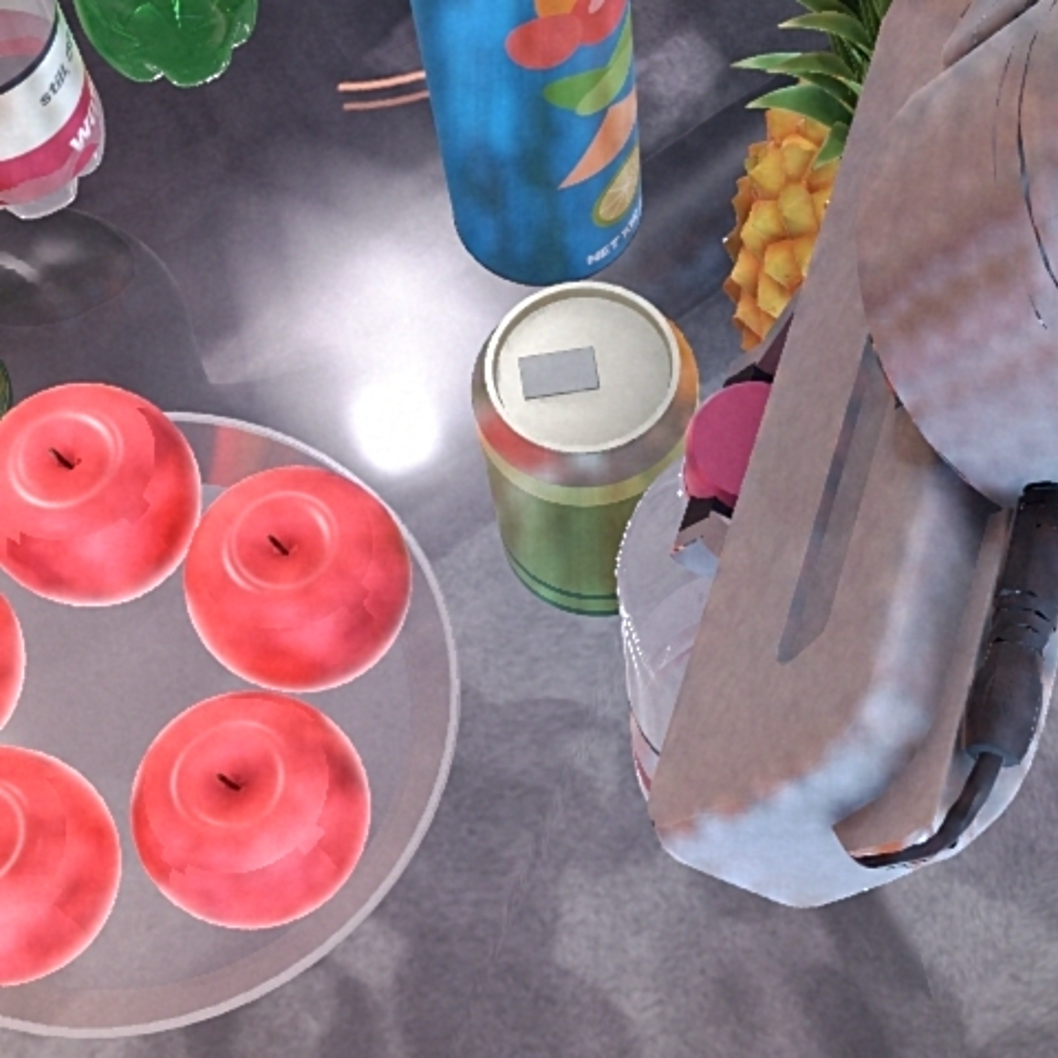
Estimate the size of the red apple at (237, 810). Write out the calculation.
True size ≈ 6.8 cm
Edge pixels: (130, 810), (369, 810)
Size in the image = 369 - 130 = 239 px
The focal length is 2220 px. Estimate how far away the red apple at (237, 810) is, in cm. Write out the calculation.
Distance from the camera = focal length × true size / size in the image = 2220 × 6.8 / 239 = 63.2 cm
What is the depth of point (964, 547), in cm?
36.2
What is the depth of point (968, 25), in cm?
37.1
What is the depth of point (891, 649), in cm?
35.1
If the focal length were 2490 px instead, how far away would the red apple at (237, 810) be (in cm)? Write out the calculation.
Distance from the camera = focal length × true size / size in the image = 2490 × 6.8 / 239 = 70.8 cm
